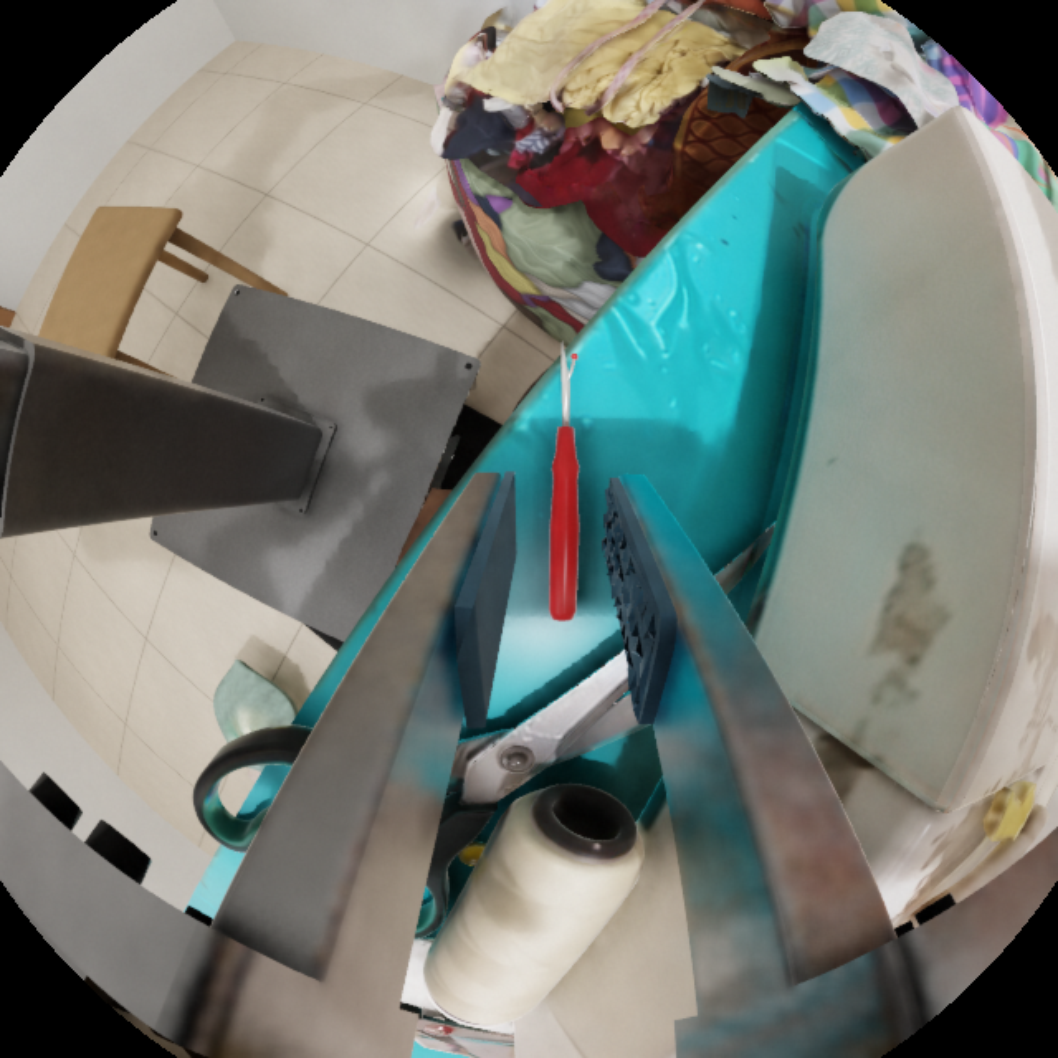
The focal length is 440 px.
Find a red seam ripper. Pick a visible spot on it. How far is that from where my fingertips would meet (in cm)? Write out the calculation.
Where the fingertips would meet: at (559, 514), depth ≈ 9.8 cm
Red seam ripper: at (571, 467), depth ≈ 11.8 cm
Forward = object depth − fingertip depth = 11.8 − 9.8 = 2.0 cm
Right of the fingertips ≈ 0.5 cm
Down from the fingertips ≈ -1.4 cm
Total distance = √(forward² + right² + down²) = √(2.0² + 0.5² + (-1.4)²) = 2.5 cm
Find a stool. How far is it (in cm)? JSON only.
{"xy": [103, 316], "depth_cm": 44.6}
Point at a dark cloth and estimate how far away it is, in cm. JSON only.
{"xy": [503, 147], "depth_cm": 53.0}
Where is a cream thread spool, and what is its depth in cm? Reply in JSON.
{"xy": [548, 840], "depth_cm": 10.1}
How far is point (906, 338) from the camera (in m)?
0.068
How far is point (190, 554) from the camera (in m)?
0.708
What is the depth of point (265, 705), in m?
0.816
